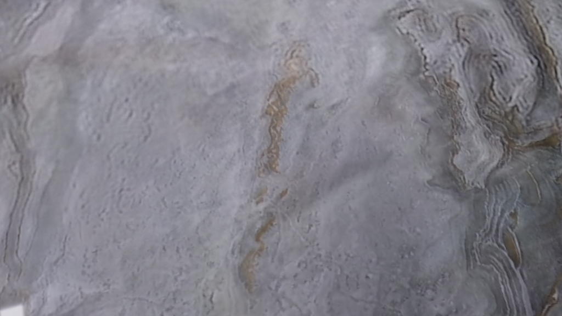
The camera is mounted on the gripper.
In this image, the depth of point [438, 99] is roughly 30.9cm.
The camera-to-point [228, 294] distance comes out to 27.7cm.
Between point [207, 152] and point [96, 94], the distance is 6.5cm.
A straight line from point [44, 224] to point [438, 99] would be 18.5cm long.
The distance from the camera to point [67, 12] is 35.0cm.
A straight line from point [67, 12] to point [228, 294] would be 17.5cm long.
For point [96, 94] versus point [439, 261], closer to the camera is point [439, 261].
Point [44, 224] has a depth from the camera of 29.8cm.
